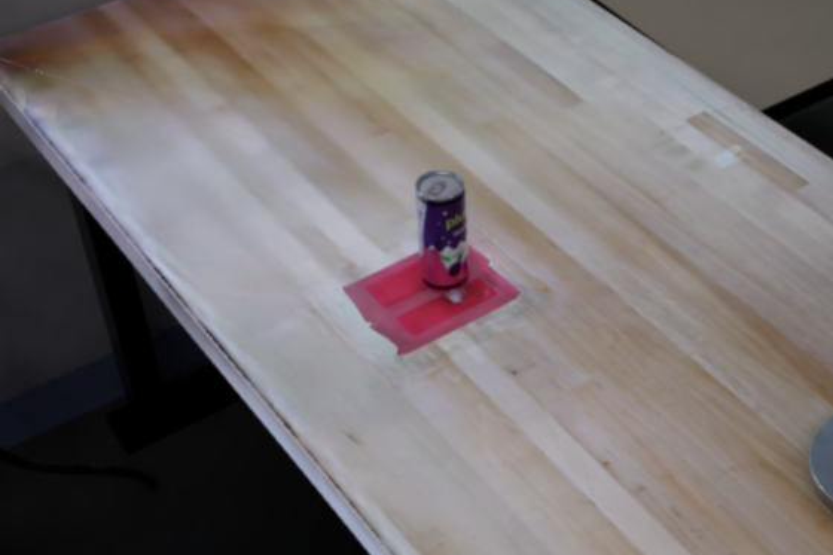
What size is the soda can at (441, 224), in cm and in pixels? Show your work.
Physical size ≈ 14.0 cm
Opposite edges: (438, 169), (446, 294)
Apparent size = √((446 - 438)² + (294 - 169)²) = 125 px
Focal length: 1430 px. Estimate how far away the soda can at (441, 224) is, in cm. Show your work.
Distance from the camera = focal length · physical size / apparent size = 1430 · 14.0 / 125 = 160.2 cm
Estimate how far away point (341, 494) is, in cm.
136.5
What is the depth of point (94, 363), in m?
2.415
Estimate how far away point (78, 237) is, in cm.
225.8
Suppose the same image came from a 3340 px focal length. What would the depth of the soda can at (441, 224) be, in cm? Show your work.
Distance from the camera = focal length · physical size / apparent size = 3340 · 14.0 / 125 = 374.1 cm
